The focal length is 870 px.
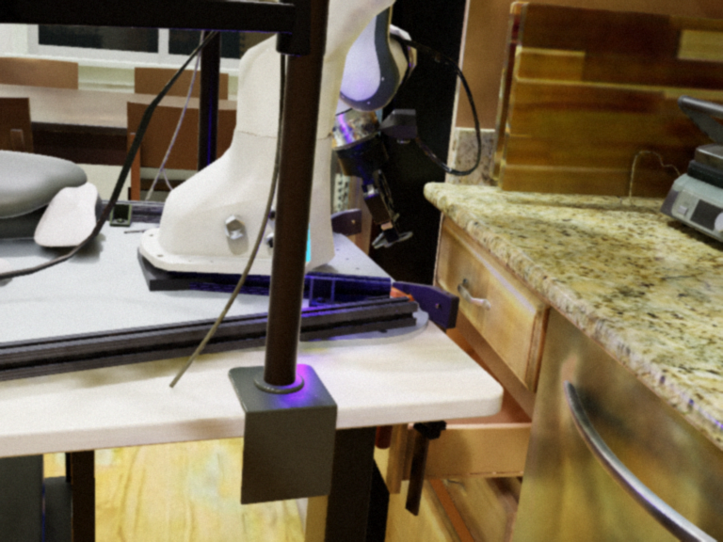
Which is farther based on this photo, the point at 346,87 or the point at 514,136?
the point at 514,136

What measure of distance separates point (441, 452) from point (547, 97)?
61.2cm

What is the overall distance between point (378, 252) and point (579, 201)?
37.6cm

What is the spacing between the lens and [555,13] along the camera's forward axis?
1.38 m

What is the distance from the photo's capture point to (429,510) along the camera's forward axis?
147.3 centimetres

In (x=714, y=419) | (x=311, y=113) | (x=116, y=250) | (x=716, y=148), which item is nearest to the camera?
(x=311, y=113)

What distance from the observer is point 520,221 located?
134.5 cm

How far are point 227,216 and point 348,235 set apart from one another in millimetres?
321

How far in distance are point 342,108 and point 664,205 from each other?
542 millimetres

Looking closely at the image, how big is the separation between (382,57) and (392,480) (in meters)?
0.57

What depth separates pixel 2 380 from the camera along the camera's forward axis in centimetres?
69.1

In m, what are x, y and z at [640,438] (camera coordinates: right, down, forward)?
(0.279, 0.168, 0.870)

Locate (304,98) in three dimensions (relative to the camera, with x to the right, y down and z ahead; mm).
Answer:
(-43, -129, 652)

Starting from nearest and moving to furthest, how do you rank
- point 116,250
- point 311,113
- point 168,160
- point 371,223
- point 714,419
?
point 311,113
point 714,419
point 116,250
point 371,223
point 168,160

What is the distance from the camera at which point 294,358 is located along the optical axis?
725mm

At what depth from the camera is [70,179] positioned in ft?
3.41

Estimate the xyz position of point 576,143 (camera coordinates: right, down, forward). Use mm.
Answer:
(361, -214, 1459)

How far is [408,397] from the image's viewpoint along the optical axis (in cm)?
74.8

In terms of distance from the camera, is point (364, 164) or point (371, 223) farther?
point (371, 223)

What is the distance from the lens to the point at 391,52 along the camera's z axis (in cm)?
120.5

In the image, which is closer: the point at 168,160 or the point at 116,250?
the point at 116,250

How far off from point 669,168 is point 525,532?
27.95 inches

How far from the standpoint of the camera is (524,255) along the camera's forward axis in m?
1.16
